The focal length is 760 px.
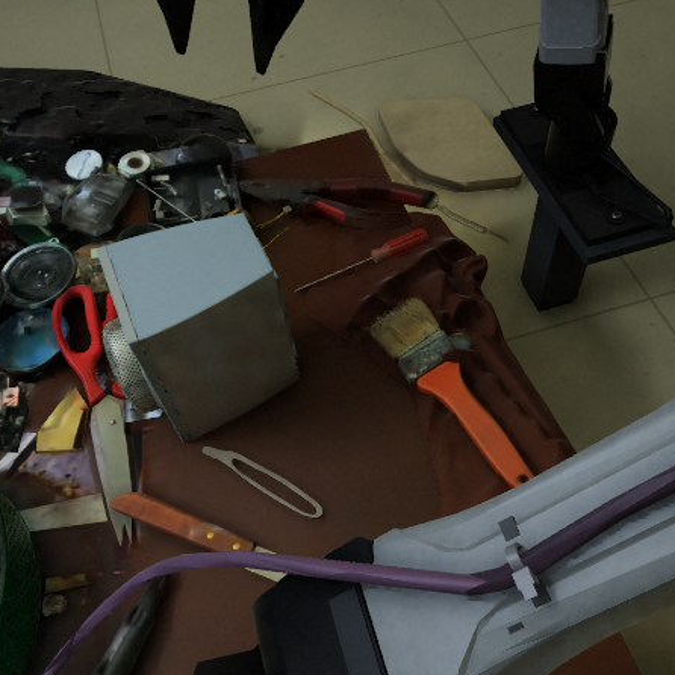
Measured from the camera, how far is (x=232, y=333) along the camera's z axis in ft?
1.889

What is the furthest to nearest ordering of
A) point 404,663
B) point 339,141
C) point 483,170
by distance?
point 483,170 > point 339,141 > point 404,663

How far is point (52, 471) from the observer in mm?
643

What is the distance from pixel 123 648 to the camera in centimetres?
53.6

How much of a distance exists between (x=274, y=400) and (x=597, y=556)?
1.534 ft

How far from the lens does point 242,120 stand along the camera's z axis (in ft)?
3.867

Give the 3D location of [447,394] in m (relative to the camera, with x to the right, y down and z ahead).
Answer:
(0.093, 0.048, 0.646)

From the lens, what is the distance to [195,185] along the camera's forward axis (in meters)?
0.835

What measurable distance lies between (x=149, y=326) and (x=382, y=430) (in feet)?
0.733

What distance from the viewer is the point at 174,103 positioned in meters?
1.215

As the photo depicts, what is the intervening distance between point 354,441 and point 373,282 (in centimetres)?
17.1

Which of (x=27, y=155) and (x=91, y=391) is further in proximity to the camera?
(x=27, y=155)

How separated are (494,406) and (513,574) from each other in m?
0.428

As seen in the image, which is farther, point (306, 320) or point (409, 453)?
point (306, 320)

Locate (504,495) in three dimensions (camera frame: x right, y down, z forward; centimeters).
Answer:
(5.5, 5.2, 25.0)

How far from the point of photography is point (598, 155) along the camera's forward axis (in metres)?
0.748

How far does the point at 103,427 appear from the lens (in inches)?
25.90

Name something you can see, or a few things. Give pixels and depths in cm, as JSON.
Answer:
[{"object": "blue round dish", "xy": [20, 332], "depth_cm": 71.7}, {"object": "red handled scissors", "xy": [105, 407], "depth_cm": 66.9}, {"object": "beige slab", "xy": [465, 152], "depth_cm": 110.3}, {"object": "yellow paper scrap", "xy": [68, 427], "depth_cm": 66.5}]
